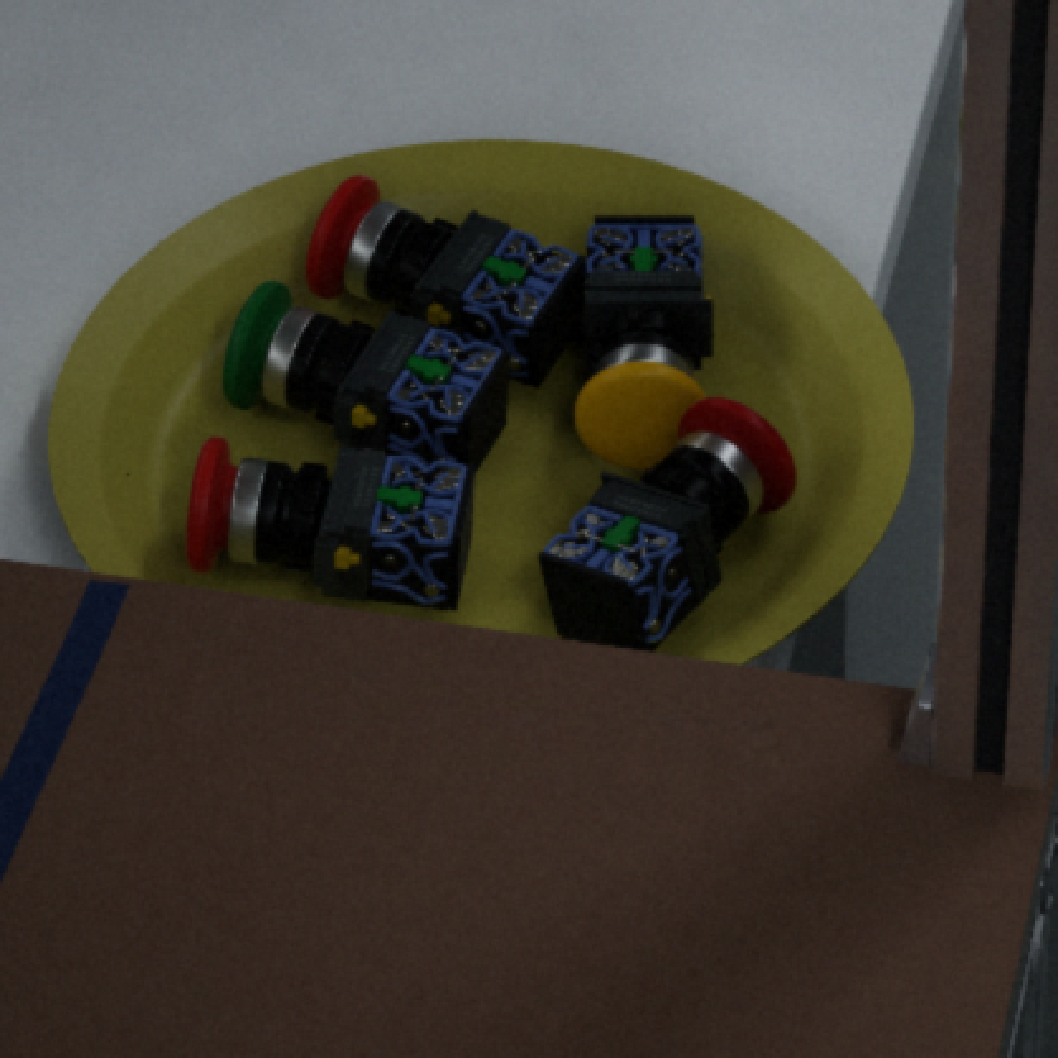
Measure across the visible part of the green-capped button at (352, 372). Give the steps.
Physical size ≈ 8.5 cm
Edges: (230, 332), (506, 423)
Size in pixels = √((506 - 230)² + (423 - 332)²) = 291 px
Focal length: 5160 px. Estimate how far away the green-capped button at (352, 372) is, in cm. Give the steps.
Depth = focal length · physical size / size in pixels = 5160 · 8.5 / 291 = 150.7 cm
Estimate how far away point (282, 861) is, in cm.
129.7
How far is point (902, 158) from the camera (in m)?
1.622
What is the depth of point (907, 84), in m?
1.649
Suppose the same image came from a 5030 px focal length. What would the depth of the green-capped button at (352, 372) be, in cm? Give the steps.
Depth = focal length · physical size / size in pixels = 5030 · 8.5 / 291 = 146.9 cm
